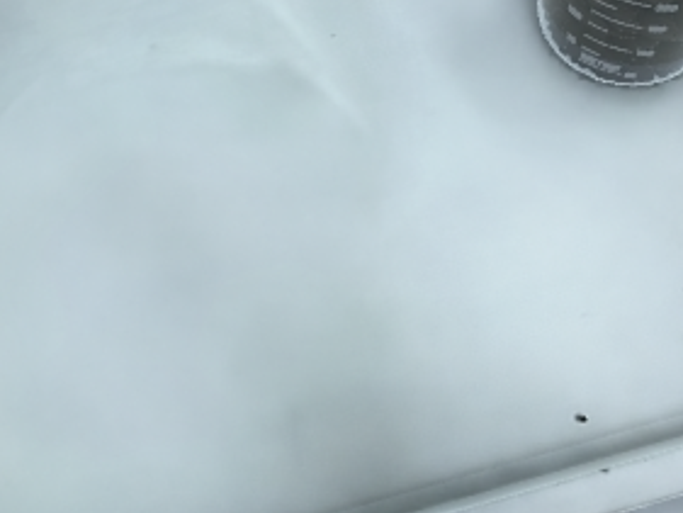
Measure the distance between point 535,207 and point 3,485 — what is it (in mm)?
195

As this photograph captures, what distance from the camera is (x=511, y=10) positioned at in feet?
1.06

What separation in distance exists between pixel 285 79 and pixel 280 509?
0.16 meters

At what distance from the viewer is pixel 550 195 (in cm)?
29.0

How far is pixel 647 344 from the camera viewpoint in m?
0.27

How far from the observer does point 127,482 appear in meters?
0.26

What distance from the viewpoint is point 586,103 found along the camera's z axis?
11.96 inches

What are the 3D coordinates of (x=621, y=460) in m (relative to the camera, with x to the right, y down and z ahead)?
(0.081, 0.059, 0.233)

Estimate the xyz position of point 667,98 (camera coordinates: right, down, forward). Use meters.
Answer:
(0.123, -0.059, 0.303)

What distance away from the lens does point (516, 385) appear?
0.864 ft

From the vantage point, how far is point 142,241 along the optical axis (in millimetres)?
293

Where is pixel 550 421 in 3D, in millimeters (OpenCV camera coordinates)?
(67, 52, 258)

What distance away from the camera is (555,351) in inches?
10.51

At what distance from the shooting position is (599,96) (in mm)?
305
